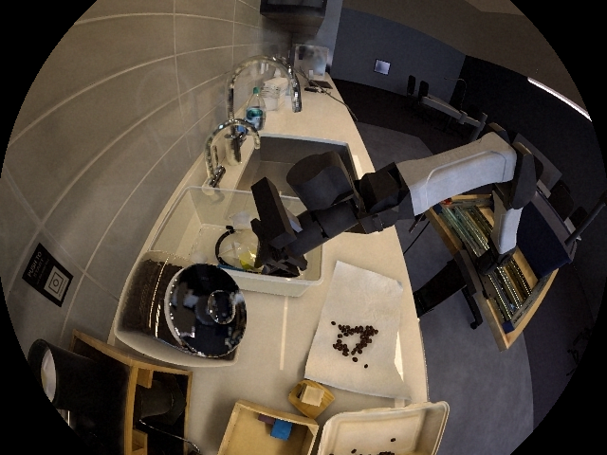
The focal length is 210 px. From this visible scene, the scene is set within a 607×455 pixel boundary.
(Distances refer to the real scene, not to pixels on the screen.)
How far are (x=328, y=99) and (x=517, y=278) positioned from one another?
5.380 ft

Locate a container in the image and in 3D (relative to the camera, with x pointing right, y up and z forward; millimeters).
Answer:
(137, 319), at (-189, -106, 174)

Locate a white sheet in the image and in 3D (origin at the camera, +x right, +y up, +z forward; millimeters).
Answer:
(365,304), at (135, -169, 428)

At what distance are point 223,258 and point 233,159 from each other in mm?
384

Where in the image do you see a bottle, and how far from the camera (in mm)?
(259, 107), 821 mm

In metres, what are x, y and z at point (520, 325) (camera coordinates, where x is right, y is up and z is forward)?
(0.693, -0.314, 0.365)

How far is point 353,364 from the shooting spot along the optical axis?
33.8cm

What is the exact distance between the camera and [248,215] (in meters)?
0.49

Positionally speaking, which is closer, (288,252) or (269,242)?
(269,242)

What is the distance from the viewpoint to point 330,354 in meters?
0.35

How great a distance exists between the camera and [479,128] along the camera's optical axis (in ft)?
2.10

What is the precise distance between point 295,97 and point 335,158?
387mm

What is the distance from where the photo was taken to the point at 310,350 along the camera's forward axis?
349mm

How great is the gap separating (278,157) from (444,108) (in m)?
0.78

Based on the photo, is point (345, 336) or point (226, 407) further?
point (345, 336)

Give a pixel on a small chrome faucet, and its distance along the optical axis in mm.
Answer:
(215, 172), 535 mm

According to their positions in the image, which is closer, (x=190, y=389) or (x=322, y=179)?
(x=322, y=179)

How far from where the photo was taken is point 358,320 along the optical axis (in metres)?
0.40

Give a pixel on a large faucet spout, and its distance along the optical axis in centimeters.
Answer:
[237, 70], 45.8 centimeters

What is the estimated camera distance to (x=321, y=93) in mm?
1556

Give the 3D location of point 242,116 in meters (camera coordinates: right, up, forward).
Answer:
(-0.283, 0.515, 0.859)

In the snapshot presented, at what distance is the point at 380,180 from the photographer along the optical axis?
0.27m
